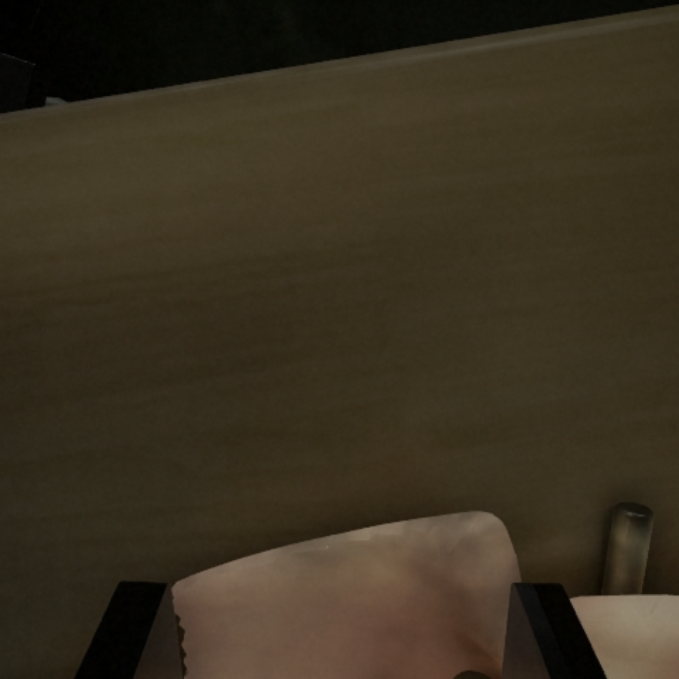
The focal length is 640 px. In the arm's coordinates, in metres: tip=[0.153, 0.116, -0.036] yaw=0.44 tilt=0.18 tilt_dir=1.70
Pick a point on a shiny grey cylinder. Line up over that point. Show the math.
Shiny grey cylinder: pixel (617, 573)
Where the gripper would land: (334, 539)
Gap right in the picture ≈ 0.069 m
Gap up in the picture ≈ -0.020 m
Picture right, in the arm's axes = (cos(yaw), sin(yaw)) = (cos(0.44), sin(0.44)) = (0.905, 0.426)
Picture up, in the arm's axes = (-sin(yaw), cos(yaw)) = (-0.426, 0.905)
Move = gap right × picture right + gap up × picture up = 0.069 × (0.905, 0.426) + (-0.020) × (-0.426, 0.905) = (0.071, 0.011) m
New position = tip + move = (0.153, 0.116) + (0.071, 0.011) = (0.224, 0.127) m
Distance to move = √(0.071² + 0.011²) = 0.072 m
Lined up already (within 0.02 m)? 0.072 ≥ 0.02, so no
